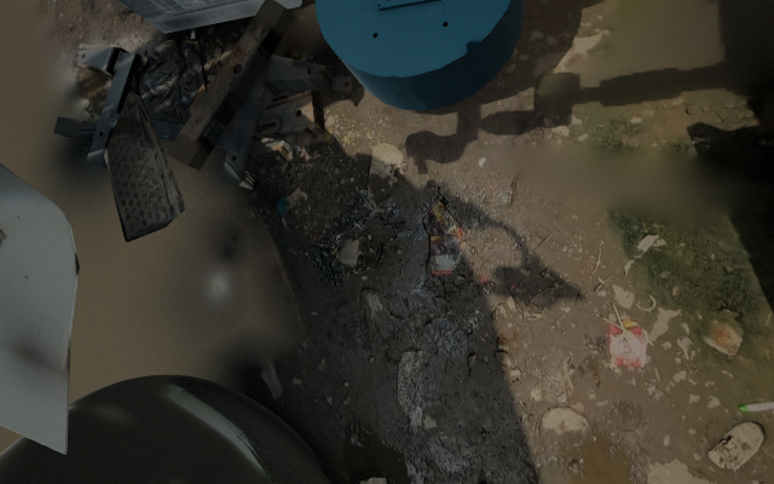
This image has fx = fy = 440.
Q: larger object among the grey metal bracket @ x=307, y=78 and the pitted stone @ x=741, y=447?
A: grey metal bracket
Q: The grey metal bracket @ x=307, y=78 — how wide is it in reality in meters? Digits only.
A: 0.10
